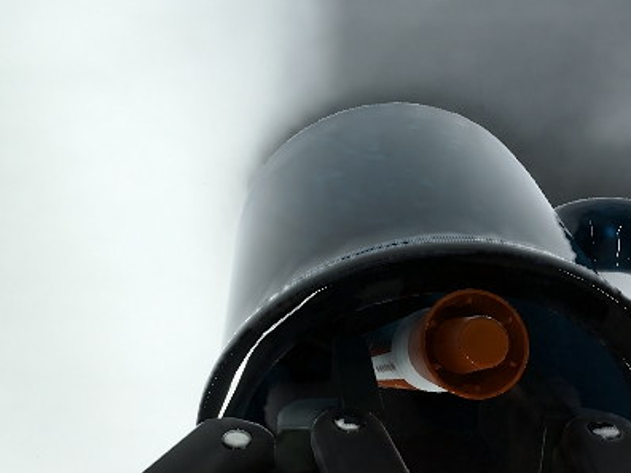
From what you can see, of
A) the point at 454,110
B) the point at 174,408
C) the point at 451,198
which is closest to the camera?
the point at 451,198

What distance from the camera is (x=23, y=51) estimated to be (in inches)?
8.01

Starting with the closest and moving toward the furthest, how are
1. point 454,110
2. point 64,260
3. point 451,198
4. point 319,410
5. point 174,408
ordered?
point 319,410 < point 451,198 < point 454,110 < point 64,260 < point 174,408

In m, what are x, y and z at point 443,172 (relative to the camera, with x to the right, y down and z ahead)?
(0.030, -0.015, 0.171)

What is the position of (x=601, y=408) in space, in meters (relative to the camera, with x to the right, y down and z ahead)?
(0.067, 0.040, 0.176)

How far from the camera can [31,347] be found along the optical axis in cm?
25.9

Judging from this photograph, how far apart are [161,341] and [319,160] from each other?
0.349ft

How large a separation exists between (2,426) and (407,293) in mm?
208

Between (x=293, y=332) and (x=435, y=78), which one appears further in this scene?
(x=435, y=78)

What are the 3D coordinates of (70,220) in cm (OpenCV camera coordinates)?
(-8.0, -0.5, 23.2)

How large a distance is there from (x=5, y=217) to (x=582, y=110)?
0.601 feet

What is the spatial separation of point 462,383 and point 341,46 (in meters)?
0.109

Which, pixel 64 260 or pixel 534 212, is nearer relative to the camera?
pixel 534 212

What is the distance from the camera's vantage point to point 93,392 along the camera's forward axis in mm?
271

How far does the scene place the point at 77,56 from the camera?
0.672 ft

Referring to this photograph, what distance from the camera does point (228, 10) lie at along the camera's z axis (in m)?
0.200

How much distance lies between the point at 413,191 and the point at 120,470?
0.195m

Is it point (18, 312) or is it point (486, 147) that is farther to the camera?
point (18, 312)

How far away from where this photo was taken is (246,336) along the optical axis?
0.143m

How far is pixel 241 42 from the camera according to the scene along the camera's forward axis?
0.205 m

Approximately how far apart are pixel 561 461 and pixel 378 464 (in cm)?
3.7

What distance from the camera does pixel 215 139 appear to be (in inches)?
8.66

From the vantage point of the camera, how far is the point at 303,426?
0.131 m
